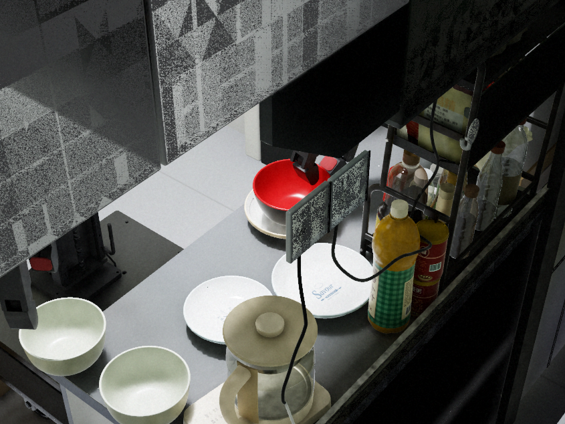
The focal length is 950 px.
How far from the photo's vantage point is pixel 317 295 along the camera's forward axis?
1.813 meters

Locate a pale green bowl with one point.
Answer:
[136, 376]

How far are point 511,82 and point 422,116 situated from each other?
0.166 metres

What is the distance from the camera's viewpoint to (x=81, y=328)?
5.684 feet

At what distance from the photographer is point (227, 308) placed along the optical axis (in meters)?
1.787

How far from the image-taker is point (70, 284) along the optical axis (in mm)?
2336

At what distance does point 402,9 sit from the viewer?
1168 millimetres

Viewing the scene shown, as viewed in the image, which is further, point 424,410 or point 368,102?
point 424,410

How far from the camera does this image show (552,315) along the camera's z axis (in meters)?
2.515

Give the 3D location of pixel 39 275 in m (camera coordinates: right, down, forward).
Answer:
(-0.618, 0.161, 2.417)

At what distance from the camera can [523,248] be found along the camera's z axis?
2.025m

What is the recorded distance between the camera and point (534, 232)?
2.043 metres

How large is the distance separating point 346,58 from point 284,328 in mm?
527

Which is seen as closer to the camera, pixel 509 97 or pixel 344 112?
pixel 344 112

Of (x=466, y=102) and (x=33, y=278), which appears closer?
(x=466, y=102)

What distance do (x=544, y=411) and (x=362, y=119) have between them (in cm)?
166.8

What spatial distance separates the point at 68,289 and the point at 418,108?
1325 millimetres

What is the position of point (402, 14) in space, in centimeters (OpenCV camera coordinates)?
(14.8, -24.3, 117.5)
